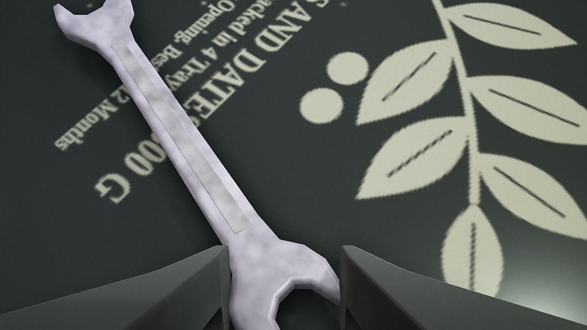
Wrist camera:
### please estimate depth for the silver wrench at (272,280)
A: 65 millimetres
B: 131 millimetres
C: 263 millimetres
B

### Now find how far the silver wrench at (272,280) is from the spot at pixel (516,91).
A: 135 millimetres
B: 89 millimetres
B

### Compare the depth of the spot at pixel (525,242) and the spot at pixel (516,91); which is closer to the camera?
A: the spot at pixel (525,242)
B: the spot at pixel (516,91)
A

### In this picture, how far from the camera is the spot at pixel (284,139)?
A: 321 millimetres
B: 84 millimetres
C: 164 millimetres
C

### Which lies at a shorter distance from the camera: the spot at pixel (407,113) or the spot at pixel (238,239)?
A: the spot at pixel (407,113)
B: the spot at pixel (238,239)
B

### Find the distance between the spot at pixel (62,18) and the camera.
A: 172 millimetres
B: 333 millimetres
A

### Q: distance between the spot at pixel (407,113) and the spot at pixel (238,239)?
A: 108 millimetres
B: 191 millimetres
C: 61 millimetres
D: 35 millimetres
C

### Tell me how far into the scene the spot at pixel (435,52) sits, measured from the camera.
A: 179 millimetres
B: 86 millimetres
A

